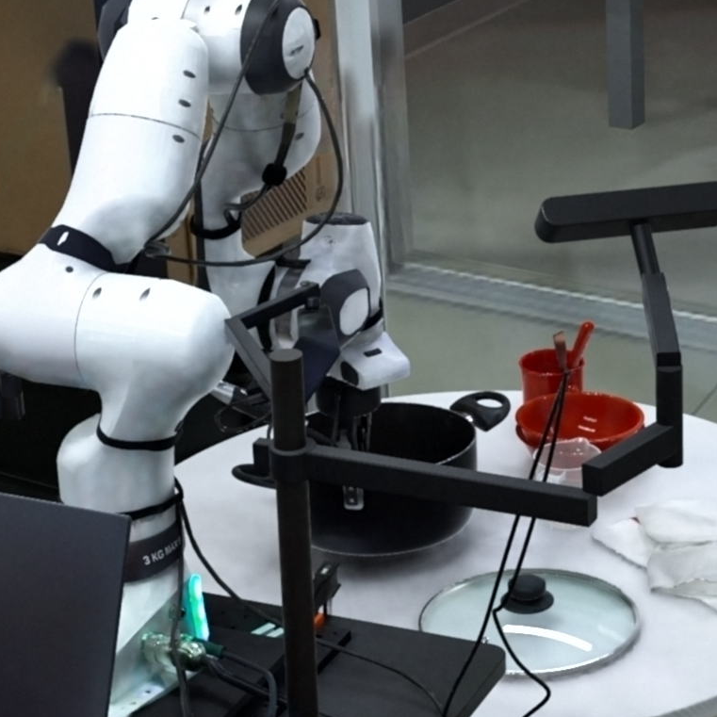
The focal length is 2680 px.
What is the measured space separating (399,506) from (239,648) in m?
0.52

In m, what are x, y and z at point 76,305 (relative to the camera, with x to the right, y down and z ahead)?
(-0.258, -0.048, 2.449)

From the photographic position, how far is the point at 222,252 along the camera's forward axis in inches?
112.83

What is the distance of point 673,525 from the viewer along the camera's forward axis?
317.4 centimetres

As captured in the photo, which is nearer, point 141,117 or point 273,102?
point 141,117

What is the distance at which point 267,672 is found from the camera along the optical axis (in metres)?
2.48

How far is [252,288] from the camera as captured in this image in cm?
287.6

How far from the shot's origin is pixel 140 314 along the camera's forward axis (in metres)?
2.42

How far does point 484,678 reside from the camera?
2.61 m

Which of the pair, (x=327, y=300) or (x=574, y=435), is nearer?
(x=327, y=300)

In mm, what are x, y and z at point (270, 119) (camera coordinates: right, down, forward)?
(-88, -241, 2698)

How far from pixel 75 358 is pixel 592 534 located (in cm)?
94.6

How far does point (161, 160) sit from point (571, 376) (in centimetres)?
113.2

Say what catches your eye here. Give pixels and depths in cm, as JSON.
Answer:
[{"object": "white towel", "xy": [714, 545], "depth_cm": 308.5}]

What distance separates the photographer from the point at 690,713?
2851 mm

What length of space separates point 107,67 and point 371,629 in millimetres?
635

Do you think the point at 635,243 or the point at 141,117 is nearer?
the point at 635,243

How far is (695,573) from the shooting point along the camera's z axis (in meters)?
3.04
